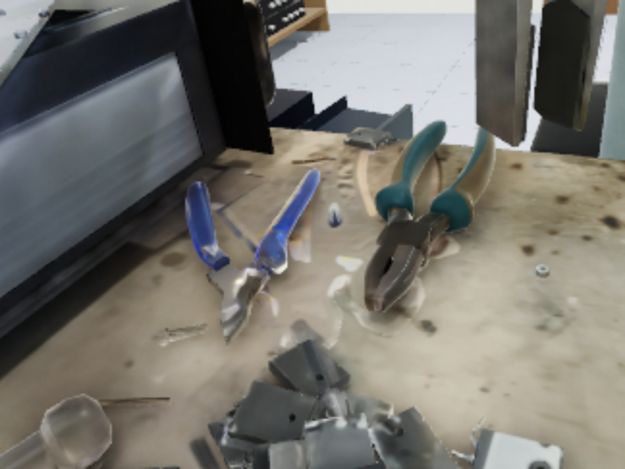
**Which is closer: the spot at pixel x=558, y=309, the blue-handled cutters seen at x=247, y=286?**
spot at pixel x=558, y=309

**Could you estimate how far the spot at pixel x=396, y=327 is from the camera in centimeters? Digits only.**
24.3

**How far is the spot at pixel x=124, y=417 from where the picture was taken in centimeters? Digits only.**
23.1

